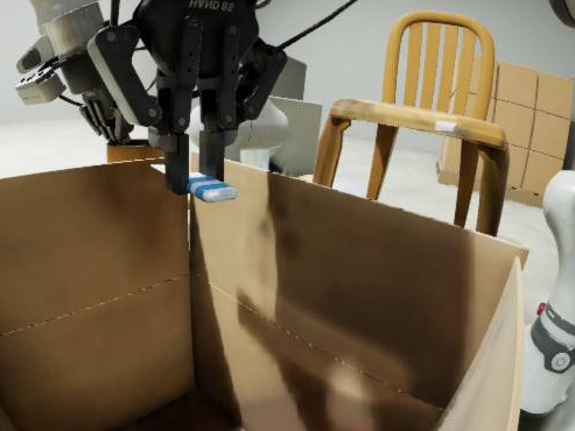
Q1. Give me the range from the camera to the brown chair at pixel (339, 117).
A1. roughly 57.7 centimeters

Q2. Give me the range from the camera to the surface at (249, 70).
A2. roughly 20.3 centimeters

Q3. Give me the range from the camera to the utility knife at pixel (204, 192).
A3. roughly 17.0 centimeters

Q4. Give me the range from the camera to the surface at (196, 361).
A4. roughly 38.0 centimeters

